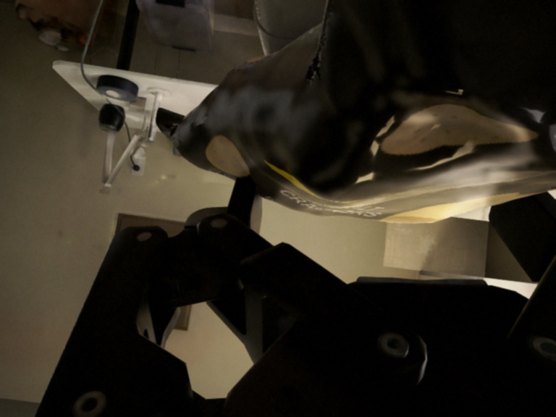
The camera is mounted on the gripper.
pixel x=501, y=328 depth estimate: 9 centimeters
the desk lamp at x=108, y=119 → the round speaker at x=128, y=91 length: 16 centimeters
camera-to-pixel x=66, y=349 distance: 8 centimeters
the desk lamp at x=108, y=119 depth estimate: 175 centimeters
